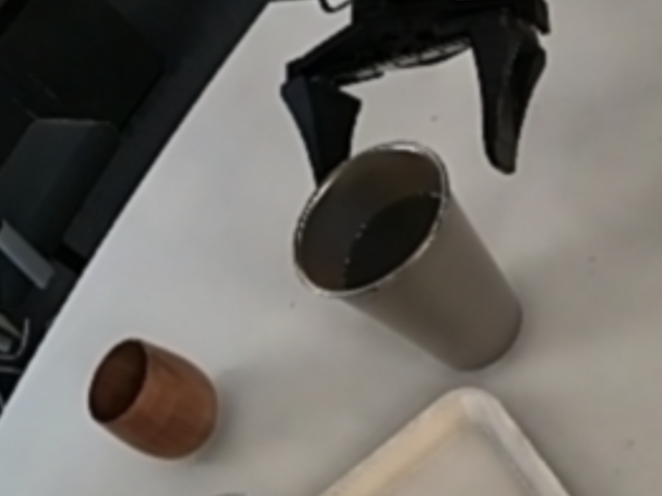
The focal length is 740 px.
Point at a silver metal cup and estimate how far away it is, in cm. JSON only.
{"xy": [425, 254], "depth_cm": 33.4}
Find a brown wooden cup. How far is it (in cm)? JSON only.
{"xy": [122, 388], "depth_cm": 50.6}
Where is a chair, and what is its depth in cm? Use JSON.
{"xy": [3, 264], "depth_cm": 147.6}
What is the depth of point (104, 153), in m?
1.60
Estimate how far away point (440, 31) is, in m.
0.39
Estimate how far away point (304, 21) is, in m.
0.77
